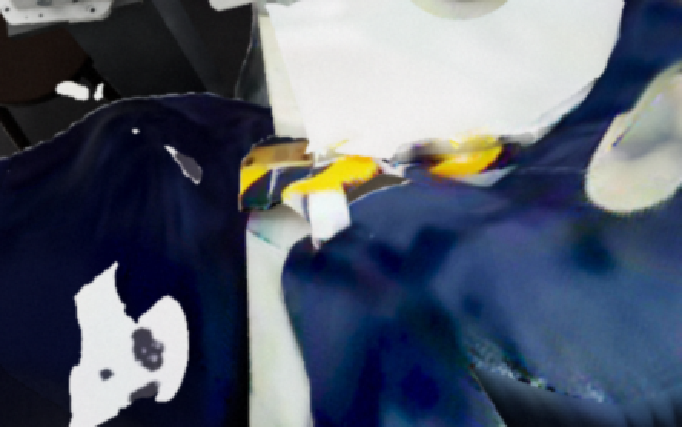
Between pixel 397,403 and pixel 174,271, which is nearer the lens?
pixel 397,403

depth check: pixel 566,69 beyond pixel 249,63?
no

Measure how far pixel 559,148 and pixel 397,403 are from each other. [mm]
363 mm

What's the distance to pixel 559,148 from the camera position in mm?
989 mm

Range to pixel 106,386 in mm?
1008 mm

